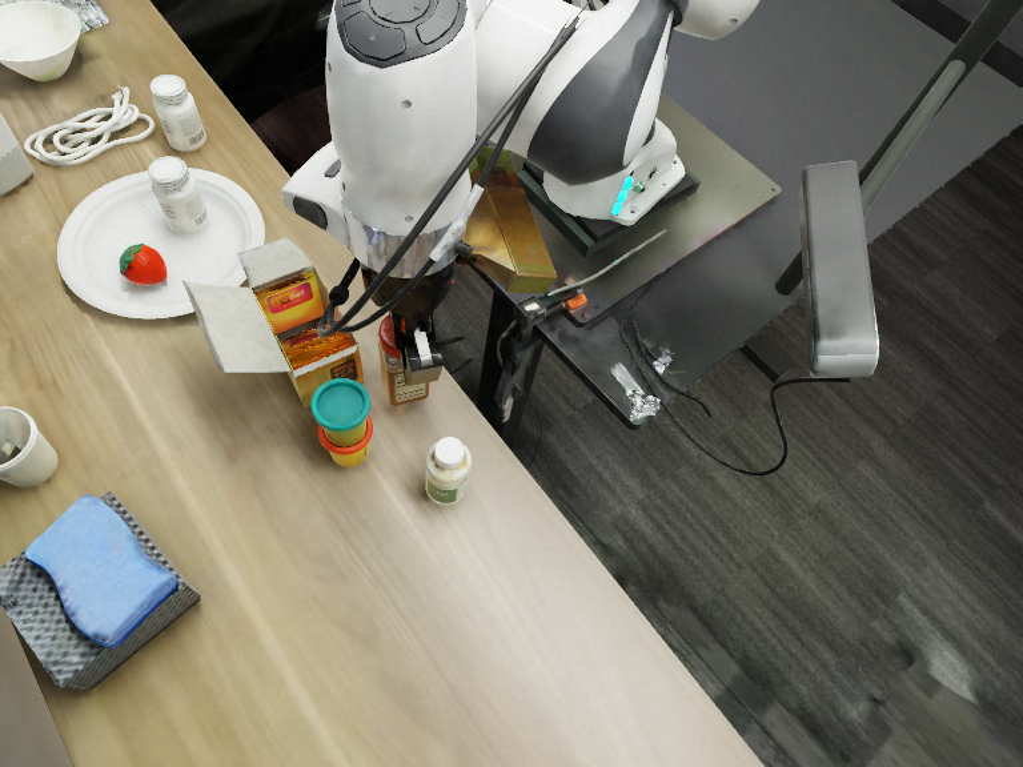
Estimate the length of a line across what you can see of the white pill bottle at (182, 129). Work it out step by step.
True size ≈ 6.2 cm
Endpoints: (174, 105), (190, 151)
Size in pixels = √((190 - 174)² + (151 - 105)²) = 49 px
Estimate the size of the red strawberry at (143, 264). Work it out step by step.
True size ≈ 4.4 cm
Endpoints: (143, 244), (143, 284)
Size in pixels = 284 - 244 = 40 px
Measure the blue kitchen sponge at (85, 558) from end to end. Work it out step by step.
True size ≈ 11.1 cm
Endpoints: (52, 523), (144, 620)
Size in pixels = √((144 - 52)² + (620 - 523)²) = 134 px
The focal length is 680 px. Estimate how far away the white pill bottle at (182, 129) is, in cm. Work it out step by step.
Distance from the camera = focal length × true size / size in pixels = 680 × 6.2 / 49 = 86.0 cm
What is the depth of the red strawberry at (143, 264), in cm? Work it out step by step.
Distance from the camera = focal length × true size / size in pixels = 680 × 4.4 / 40 = 74.8 cm
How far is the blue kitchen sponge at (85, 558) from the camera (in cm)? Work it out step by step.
Distance from the camera = focal length × true size / size in pixels = 680 × 11.1 / 134 = 56.3 cm
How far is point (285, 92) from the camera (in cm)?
149.0
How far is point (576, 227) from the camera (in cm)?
97.5
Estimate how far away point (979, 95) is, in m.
1.306
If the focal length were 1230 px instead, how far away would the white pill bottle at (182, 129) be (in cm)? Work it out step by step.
Distance from the camera = focal length × true size / size in pixels = 1230 × 6.2 / 49 = 155.6 cm
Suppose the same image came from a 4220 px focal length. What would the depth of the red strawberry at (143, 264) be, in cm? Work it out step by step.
Distance from the camera = focal length × true size / size in pixels = 4220 × 4.4 / 40 = 464.2 cm
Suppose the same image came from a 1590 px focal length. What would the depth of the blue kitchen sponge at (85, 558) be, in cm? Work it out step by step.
Distance from the camera = focal length × true size / size in pixels = 1590 × 11.1 / 134 = 131.7 cm
